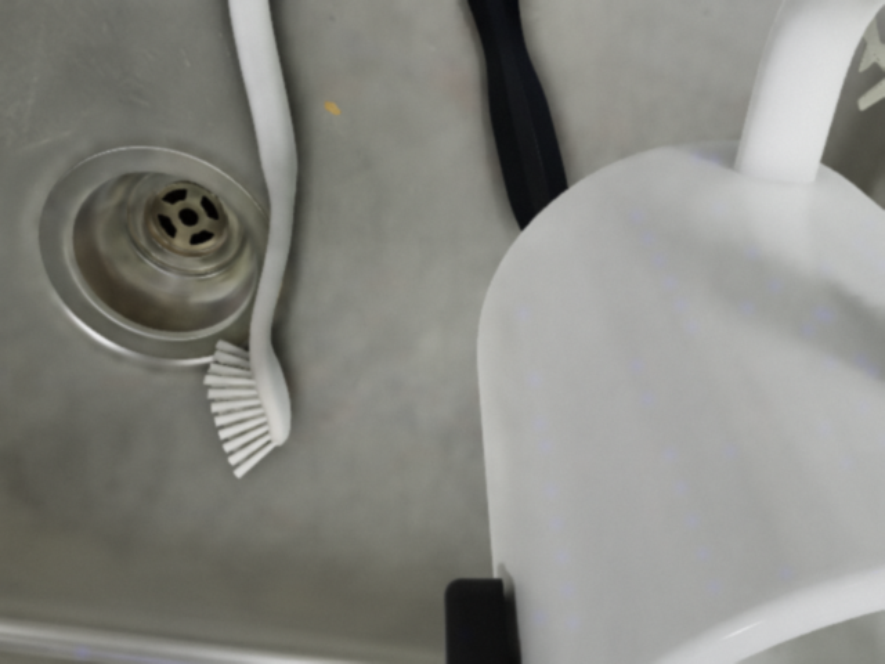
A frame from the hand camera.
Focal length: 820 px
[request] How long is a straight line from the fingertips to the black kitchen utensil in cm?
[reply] 26.0cm.
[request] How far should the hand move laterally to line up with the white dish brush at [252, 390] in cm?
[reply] 10.1cm left.
